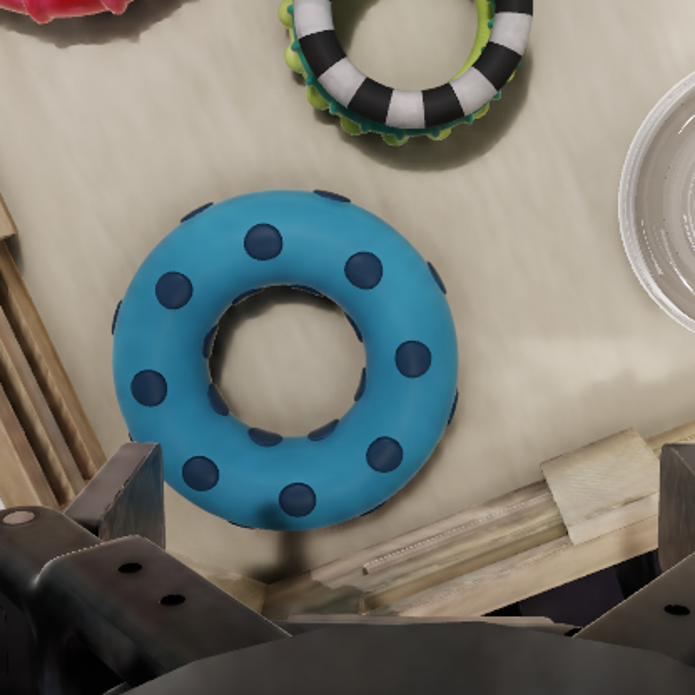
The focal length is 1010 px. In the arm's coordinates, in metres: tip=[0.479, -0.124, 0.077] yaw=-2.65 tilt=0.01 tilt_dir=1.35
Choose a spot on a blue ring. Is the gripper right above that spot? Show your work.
Blue ring: at (388, 416)
Going straight down, the gripper lands at: (408, 380)
Offset right in the picture ≈ -0.006 m
Offset up in the picture ≈ -0.011 m
Picture right, in the arm's axes = (cos(yaw), sin(yaw)) = (cos(-2.65), sin(-2.65)) = (-0.882, -0.472)
Picture up, in the arm's axes = (-sin(yaw), cos(yaw)) = (0.472, -0.882)
Move = offset right * picture right + offset up * picture up = -0.006 * (-0.882, -0.472) + (-0.011) * (0.472, -0.882) = (0.000, 0.013) m
New position = tip + move = (0.479, -0.124) + (0.000, 0.013) = (0.479, -0.111) m
Distance to move = sqrt(0.000^2 + 0.013^2) = 0.013 m
Lined up (within 0.02 m)? 0.013 < 0.02, so yes
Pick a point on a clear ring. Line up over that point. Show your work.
Clear ring: at (670, 238)
Going straight down, the gripper lands at: (408, 380)
Offset right in the picture ≈ 0.071 m
Offset up in the picture ≈ 0.037 m
Picture right, in the arm's axes = (cos(yaw), sin(yaw)) = (cos(-2.65), sin(-2.65)) = (-0.882, -0.472)
Picture up, in the arm's axes = (-sin(yaw), cos(yaw)) = (0.472, -0.882)
Move = offset right * picture right + offset up * picture up = 0.071 * (-0.882, -0.472) + 0.037 * (0.472, -0.882) = (-0.045, -0.066) m
New position = tip + move = (0.479, -0.124) + (-0.045, -0.066) = (0.434, -0.190) m
Distance to move = sqrt((-0.045)^2 + (-0.066)^2) = 0.080 m
Lined up before the move (within 0.02 m)? 0.080 >= 0.02, so no
